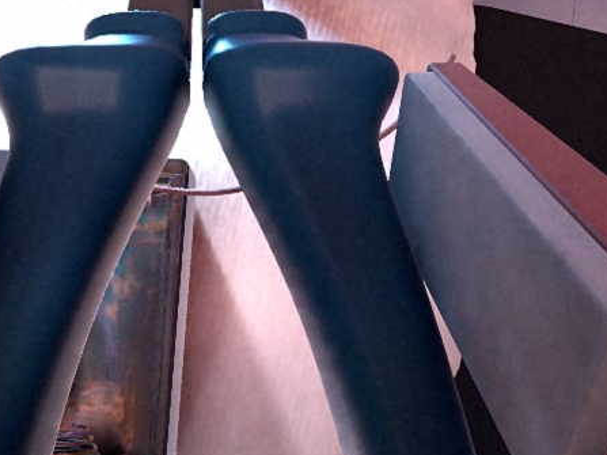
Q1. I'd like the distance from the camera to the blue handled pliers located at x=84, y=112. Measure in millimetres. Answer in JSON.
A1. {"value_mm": 67}

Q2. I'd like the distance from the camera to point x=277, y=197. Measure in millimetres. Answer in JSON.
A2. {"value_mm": 68}

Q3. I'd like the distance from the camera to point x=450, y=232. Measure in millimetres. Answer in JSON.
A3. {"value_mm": 60}

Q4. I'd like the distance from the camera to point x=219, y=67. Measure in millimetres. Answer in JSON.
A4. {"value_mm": 73}

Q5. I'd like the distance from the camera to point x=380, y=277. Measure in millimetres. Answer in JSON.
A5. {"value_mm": 64}

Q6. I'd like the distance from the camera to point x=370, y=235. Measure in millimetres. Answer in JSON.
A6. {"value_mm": 66}

